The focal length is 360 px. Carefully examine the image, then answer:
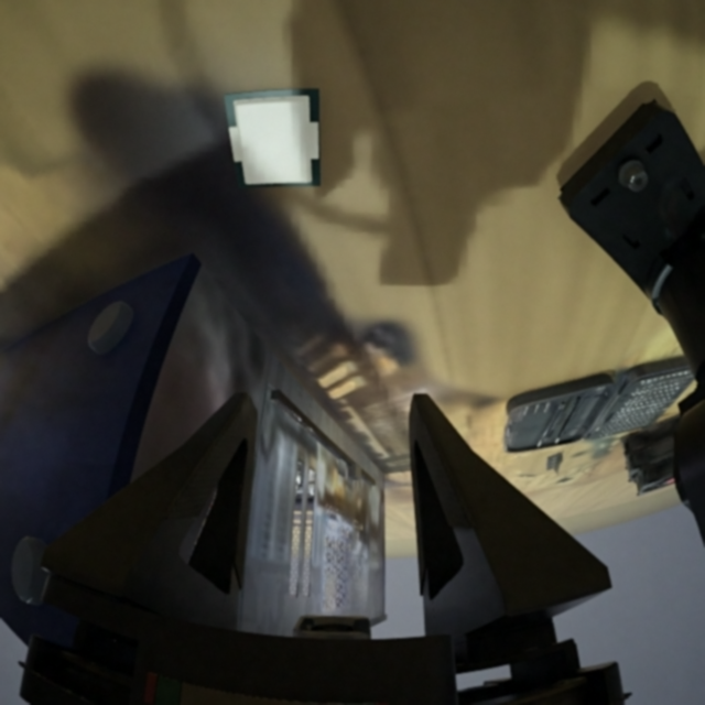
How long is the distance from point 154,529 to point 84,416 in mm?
119

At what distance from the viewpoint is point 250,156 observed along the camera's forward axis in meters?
0.131

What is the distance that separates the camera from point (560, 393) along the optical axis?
278 mm

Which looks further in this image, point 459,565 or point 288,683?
point 459,565

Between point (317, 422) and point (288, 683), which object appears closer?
point (288, 683)

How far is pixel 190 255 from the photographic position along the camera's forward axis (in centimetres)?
17.7

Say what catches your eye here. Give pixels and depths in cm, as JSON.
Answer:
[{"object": "black fan", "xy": [648, 474], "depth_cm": 37.1}, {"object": "black tool kit case", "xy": [631, 398], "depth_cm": 28.1}]

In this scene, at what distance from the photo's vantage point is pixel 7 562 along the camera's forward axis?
0.331 ft

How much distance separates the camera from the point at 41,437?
14.0 centimetres

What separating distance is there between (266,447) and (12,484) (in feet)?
0.541

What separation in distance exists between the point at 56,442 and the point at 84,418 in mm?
26

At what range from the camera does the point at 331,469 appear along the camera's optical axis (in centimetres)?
31.9

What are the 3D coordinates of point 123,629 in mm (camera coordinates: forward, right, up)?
(35, -34, -41)

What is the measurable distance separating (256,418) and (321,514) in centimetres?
19.7

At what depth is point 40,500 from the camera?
0.378ft

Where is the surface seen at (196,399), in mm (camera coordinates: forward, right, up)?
(169, -78, -23)

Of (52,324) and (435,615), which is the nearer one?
(435,615)

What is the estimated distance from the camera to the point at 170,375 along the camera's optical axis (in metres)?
0.154
